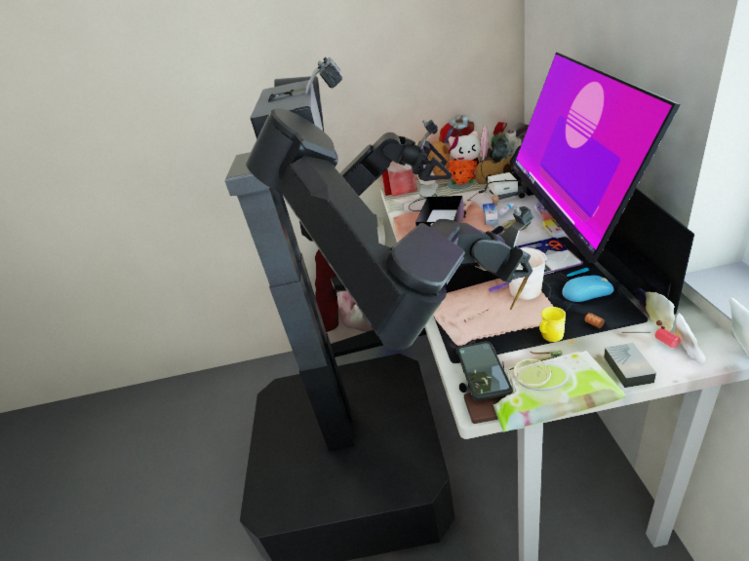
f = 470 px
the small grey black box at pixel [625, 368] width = 8.8 centimetres.
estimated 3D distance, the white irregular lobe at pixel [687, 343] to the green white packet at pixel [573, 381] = 24.6 centimetres.
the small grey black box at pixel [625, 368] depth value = 89.2 centimetres.
